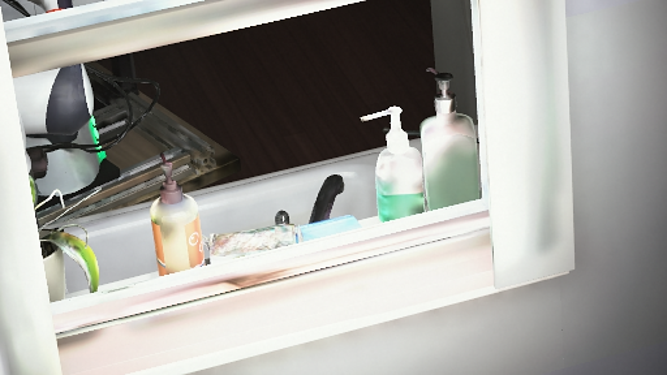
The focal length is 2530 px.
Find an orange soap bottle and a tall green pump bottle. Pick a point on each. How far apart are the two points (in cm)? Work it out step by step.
Orange soap bottle: pixel (183, 255), depth ~ 329.9 cm
Tall green pump bottle: pixel (442, 184), depth ~ 340.6 cm
Difference in the image plane ~ 35.5 cm
Depth difference = 340.6 - 329.9 = 10.7 cm
Distance = sqrt(difference in the image plane**2 + depth difference**2) = sqrt(35.5**2 + 10.7**2) = 37.1 cm
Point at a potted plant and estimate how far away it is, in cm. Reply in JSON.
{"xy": [50, 257], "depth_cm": 323.1}
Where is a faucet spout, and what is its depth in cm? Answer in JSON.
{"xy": [332, 185], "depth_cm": 373.2}
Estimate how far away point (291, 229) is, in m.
3.395
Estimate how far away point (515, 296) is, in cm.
336.3
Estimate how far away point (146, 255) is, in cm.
399.6
